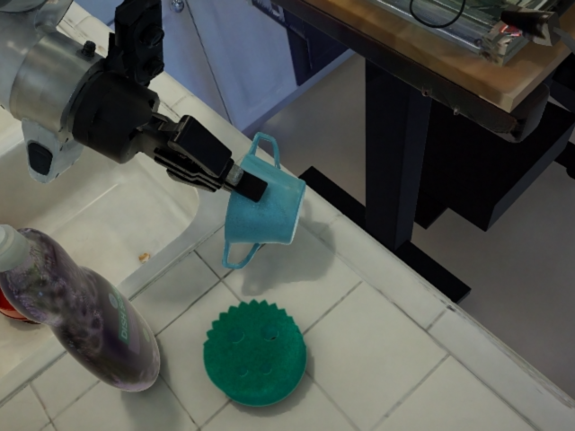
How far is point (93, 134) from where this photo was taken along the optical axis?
0.44 meters

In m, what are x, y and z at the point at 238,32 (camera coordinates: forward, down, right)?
(1.518, -0.554, -0.149)

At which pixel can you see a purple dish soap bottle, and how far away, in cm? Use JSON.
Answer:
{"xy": [94, 310], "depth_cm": 40.6}

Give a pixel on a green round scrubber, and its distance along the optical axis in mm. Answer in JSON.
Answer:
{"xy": [244, 327], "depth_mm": 486}

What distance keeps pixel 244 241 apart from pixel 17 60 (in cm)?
25.5

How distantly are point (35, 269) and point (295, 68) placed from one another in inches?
61.69

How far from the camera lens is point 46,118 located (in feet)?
1.41

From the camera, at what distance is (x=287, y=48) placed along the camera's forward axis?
1.70 m

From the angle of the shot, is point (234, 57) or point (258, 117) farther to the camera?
point (258, 117)

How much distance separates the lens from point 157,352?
511 millimetres

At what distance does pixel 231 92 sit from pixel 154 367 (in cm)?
127.5

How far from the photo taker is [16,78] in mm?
415

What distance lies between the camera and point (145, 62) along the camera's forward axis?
50.7cm

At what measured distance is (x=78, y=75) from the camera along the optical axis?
1.385ft

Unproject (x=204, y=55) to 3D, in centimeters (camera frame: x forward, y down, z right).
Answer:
(148.8, -47.6, -24.7)

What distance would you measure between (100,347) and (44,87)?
22.0 centimetres

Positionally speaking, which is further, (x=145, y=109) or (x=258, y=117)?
(x=258, y=117)

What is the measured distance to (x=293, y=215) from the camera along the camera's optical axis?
1.600ft

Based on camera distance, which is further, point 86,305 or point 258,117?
point 258,117
